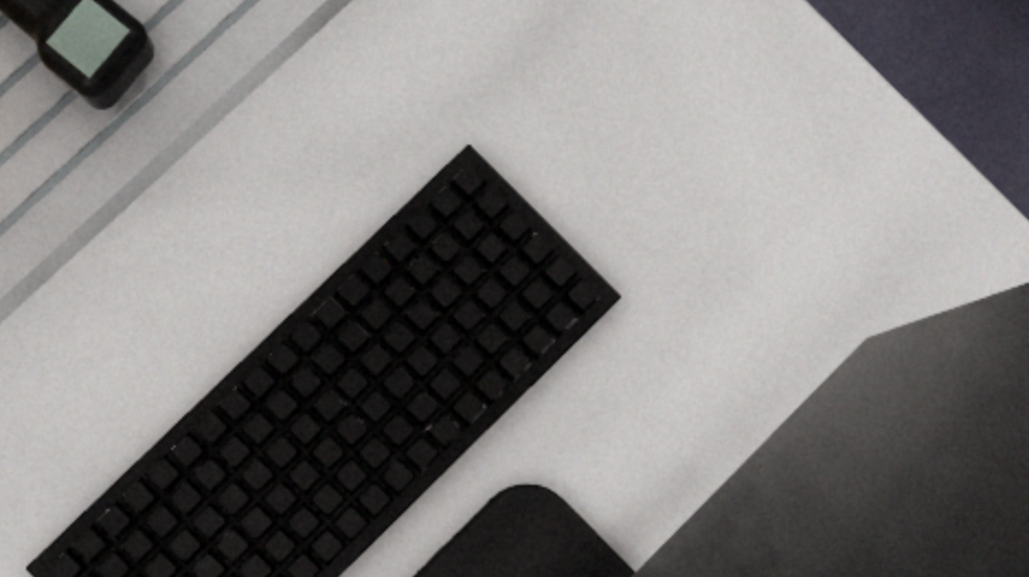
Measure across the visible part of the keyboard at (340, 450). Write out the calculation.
Actual size ≈ 12.8 cm
Opposite edges: (248, 355), (401, 513)
Size in pixels = √((401 − 248)² + (513 − 355)²) = 220 px
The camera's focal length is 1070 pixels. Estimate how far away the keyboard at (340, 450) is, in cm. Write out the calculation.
Depth = focal length × actual size / size in pixels = 1070 × 12.8 / 220 = 62.3 cm
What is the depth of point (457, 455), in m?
0.63
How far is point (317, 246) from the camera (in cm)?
64.5
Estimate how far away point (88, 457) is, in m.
0.63
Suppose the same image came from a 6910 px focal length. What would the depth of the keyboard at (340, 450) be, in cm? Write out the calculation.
Depth = focal length × actual size / size in pixels = 6910 × 12.8 / 220 = 402.0 cm
